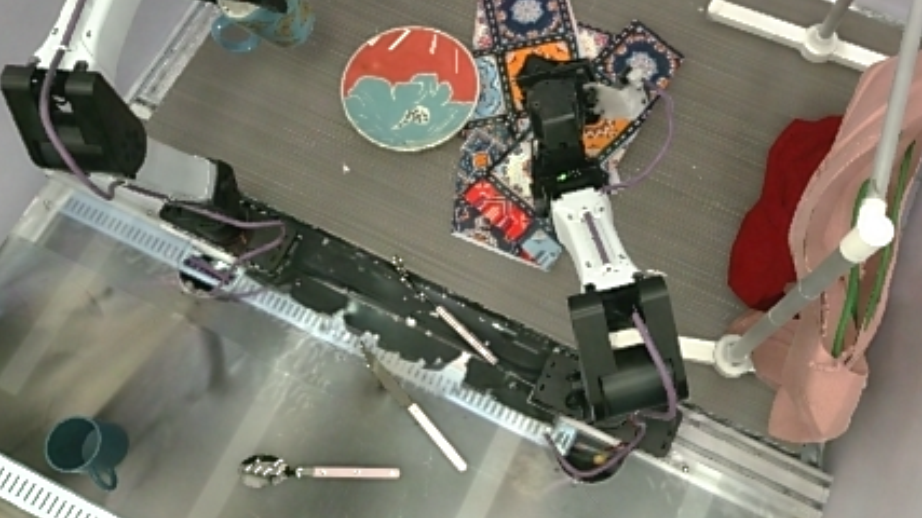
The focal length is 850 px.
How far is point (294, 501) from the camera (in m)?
1.131
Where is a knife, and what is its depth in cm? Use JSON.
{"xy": [376, 367], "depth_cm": 118.5}
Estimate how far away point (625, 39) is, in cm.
136.1
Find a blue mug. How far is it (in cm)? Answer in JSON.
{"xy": [281, 24], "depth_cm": 118.7}
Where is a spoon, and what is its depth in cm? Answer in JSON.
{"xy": [262, 471], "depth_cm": 113.9}
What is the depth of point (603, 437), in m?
1.165
